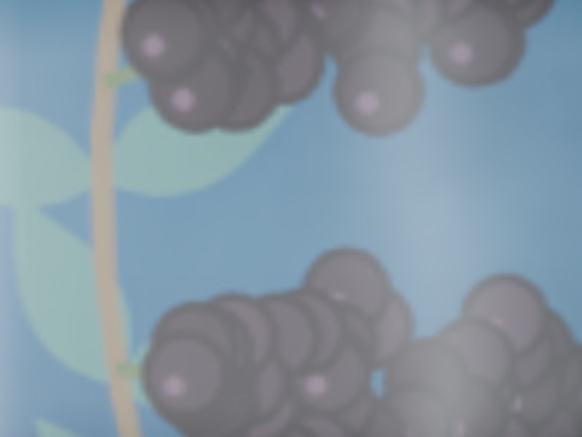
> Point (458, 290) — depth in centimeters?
approximately 12.0 centimeters
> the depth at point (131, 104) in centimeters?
approximately 12.0 centimeters
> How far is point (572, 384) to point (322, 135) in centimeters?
approximately 2.2 centimeters
